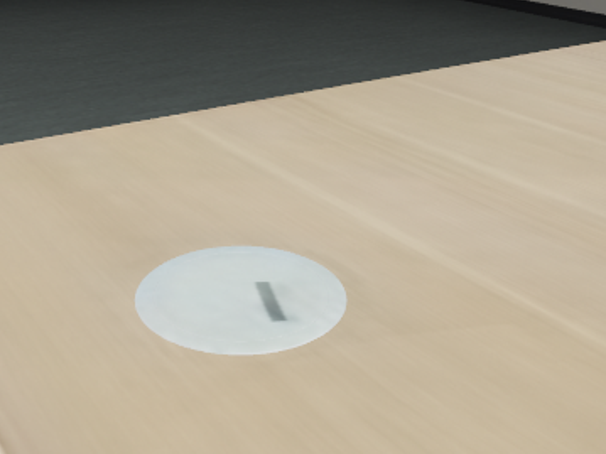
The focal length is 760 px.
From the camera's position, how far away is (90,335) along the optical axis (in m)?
0.24

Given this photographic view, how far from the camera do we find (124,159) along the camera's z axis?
1.240 feet

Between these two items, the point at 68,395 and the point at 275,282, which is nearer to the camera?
the point at 68,395

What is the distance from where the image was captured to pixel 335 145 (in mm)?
408

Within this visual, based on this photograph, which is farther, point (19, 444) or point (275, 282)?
point (275, 282)

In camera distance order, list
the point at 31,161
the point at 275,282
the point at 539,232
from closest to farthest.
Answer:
1. the point at 275,282
2. the point at 539,232
3. the point at 31,161

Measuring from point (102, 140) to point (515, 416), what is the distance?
27.2 cm

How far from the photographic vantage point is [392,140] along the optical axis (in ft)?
1.38

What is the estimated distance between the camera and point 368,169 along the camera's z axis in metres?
0.38

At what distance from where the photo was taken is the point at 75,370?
0.721 ft

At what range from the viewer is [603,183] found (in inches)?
14.70

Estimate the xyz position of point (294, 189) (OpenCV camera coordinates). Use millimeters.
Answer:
(-4, -17, 351)

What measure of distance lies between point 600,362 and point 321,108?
10.73 inches

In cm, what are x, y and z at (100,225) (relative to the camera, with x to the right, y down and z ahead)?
(-8.3, -0.1, 30.9)

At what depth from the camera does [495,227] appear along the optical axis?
32.2cm

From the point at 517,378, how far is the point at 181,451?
101 mm

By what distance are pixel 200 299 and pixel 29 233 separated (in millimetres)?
88
